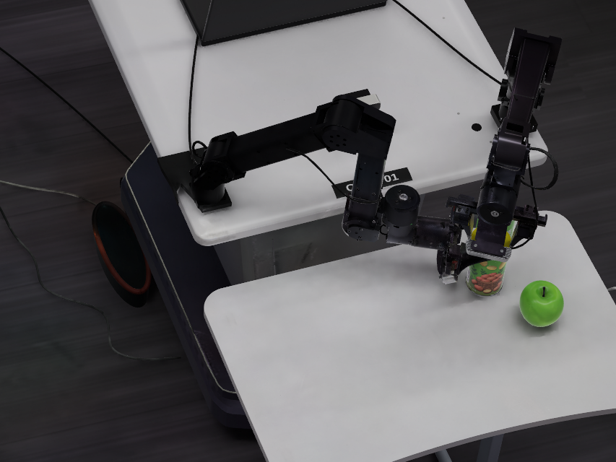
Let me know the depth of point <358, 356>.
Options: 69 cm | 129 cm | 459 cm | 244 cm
459 cm
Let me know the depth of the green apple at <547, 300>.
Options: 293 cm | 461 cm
461 cm
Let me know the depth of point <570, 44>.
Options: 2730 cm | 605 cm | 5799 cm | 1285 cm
605 cm
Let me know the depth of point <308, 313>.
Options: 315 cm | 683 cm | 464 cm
464 cm
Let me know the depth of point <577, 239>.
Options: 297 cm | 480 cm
480 cm
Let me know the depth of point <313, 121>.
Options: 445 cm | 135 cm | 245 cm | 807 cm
445 cm
